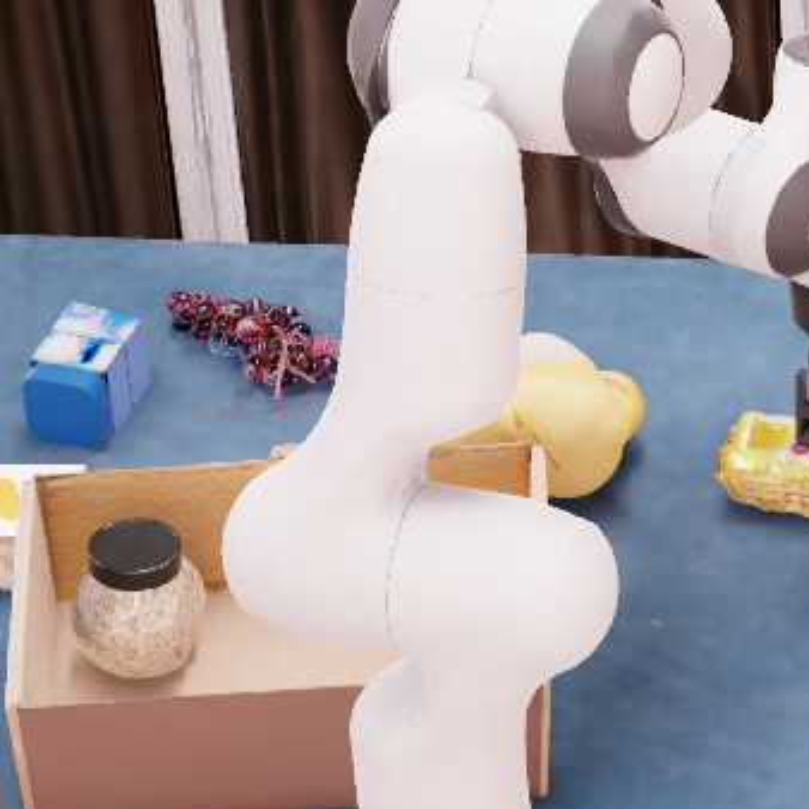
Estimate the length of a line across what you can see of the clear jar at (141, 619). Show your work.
Actual span: about 9.3 cm
Opposite edges: (71, 626), (202, 613)
Span in the image = sqrt((202 - 71)^2 + (626 - 613)^2) = 132 px
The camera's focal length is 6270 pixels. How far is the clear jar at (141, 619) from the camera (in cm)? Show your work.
Depth = focal length * actual span / span in the image = 6270 * 9.3 / 132 = 441.8 cm
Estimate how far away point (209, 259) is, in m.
4.806
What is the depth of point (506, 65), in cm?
386.8
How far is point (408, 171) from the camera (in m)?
3.828
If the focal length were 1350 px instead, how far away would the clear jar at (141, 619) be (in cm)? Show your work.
Depth = focal length * actual span / span in the image = 1350 * 9.3 / 132 = 95.1 cm
